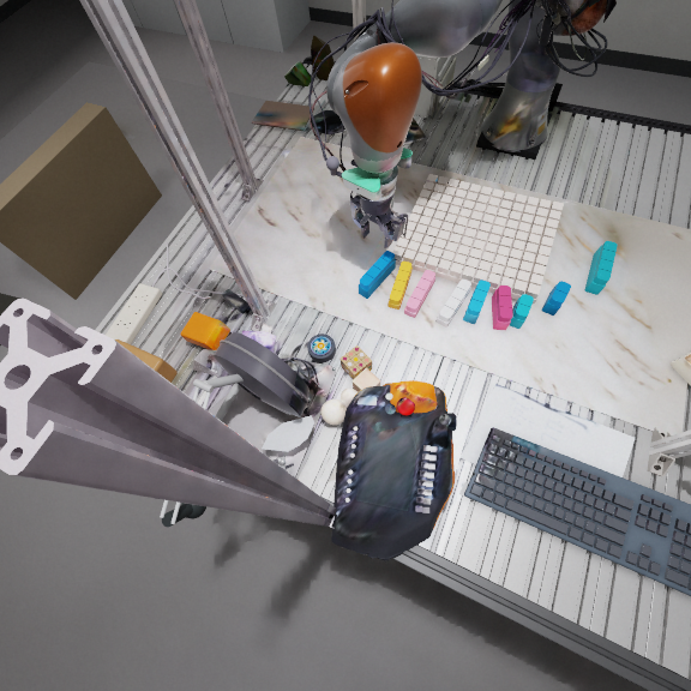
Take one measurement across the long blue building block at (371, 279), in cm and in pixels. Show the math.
True size ~ 13.6 cm
Edges: (359, 293), (394, 254)
Size in pixels = sqrt((394 - 359)**2 + (293 - 254)**2) = 52 px
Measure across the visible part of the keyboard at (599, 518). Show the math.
True size ~ 15.5 cm
Edges: (587, 550), (617, 476)
Size in pixels = sqrt((617 - 587)**2 + (550 - 476)**2) = 80 px
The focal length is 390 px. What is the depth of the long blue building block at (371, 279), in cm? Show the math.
Depth = focal length * true size / size in pixels = 390 * 13.6 / 52 = 102.0 cm
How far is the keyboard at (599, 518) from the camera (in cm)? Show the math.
Depth = focal length * true size / size in pixels = 390 * 15.5 / 80 = 75.6 cm
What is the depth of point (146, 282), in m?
1.130
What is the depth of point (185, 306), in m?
1.087
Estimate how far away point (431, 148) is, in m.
1.267
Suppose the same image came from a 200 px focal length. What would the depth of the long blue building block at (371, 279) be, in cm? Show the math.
Depth = focal length * true size / size in pixels = 200 * 13.6 / 52 = 52.3 cm
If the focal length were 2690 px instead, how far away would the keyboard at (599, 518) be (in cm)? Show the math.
Depth = focal length * true size / size in pixels = 2690 * 15.5 / 80 = 521.2 cm
